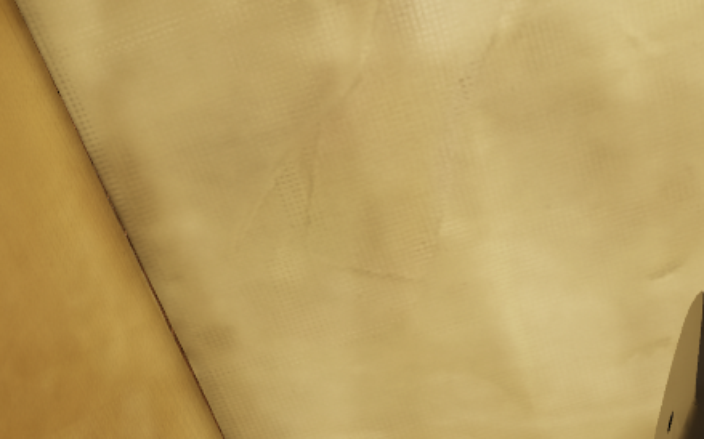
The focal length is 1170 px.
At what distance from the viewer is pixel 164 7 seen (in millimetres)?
223

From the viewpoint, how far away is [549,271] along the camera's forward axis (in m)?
0.249

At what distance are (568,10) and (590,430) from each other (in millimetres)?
104

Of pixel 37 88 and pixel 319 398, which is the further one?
pixel 319 398

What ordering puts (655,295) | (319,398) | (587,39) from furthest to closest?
1. (319,398)
2. (655,295)
3. (587,39)

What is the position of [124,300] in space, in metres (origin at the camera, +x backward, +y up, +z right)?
(-0.244, -0.017, -0.048)

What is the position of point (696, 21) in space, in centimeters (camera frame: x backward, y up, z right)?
(-21.7, 3.6, 6.3)

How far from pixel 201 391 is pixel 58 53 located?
0.089m

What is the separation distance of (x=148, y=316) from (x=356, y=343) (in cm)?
4.7

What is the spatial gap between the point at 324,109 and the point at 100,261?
0.181ft

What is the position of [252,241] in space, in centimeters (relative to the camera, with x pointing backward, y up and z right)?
(-25.0, -0.5, -2.1)

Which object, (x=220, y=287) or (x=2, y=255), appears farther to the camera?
(x=220, y=287)

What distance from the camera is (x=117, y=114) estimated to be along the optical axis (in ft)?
0.774

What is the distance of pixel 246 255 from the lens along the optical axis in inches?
9.94

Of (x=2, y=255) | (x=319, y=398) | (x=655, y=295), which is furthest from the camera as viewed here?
(x=319, y=398)

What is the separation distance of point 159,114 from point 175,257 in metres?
0.035

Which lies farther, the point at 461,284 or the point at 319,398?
the point at 319,398

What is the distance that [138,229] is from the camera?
0.251 m

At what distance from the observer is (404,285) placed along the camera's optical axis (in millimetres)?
254

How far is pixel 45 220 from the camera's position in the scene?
21.7 centimetres

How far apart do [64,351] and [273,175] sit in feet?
0.186

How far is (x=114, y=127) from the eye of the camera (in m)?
0.238

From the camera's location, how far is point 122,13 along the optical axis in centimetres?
22.4
